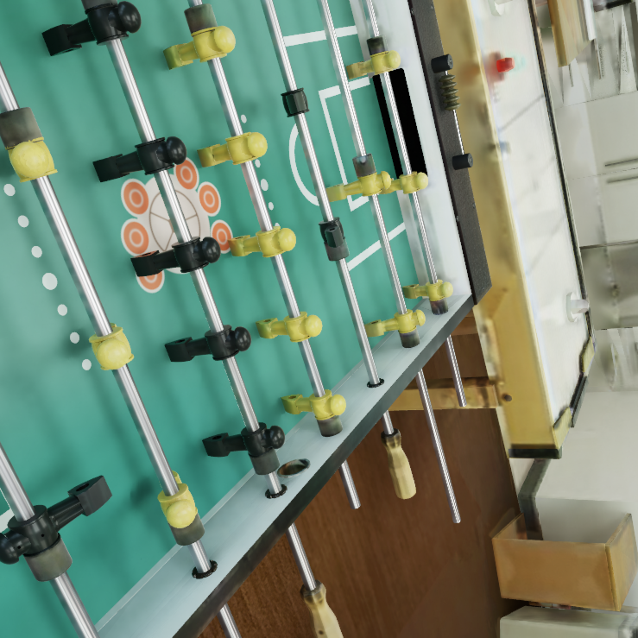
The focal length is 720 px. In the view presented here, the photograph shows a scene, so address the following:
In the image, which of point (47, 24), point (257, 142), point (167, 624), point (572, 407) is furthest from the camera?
point (572, 407)

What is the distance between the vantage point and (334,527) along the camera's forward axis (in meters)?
2.46

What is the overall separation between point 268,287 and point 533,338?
116.7 cm

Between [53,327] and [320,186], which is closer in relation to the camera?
[53,327]

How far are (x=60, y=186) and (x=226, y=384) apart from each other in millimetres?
326

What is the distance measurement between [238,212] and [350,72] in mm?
424

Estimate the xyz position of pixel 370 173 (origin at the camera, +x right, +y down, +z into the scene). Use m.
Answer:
(0.083, -0.230, 1.157)

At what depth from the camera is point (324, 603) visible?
3.130 feet

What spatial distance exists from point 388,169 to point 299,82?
29.8 centimetres

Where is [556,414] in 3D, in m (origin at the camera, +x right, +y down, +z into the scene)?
(0.736, 0.296, 2.176)

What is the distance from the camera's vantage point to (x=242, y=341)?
83.0 cm

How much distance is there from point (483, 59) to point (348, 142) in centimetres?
74.9

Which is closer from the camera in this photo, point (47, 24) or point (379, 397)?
point (47, 24)

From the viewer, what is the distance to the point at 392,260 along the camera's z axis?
120.9 centimetres

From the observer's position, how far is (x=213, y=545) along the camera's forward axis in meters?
0.84

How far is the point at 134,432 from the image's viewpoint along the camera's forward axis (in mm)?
827

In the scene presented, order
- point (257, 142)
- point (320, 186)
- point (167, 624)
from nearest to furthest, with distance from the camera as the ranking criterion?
point (167, 624), point (257, 142), point (320, 186)

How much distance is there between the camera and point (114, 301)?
82.1 cm

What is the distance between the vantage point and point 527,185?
208.2 cm

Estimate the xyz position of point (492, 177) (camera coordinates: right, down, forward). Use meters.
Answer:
(0.453, -0.368, 1.874)

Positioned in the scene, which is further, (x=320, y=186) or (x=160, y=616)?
(x=320, y=186)

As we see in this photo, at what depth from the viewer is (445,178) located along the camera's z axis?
1362 millimetres

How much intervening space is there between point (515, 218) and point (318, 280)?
0.99 m
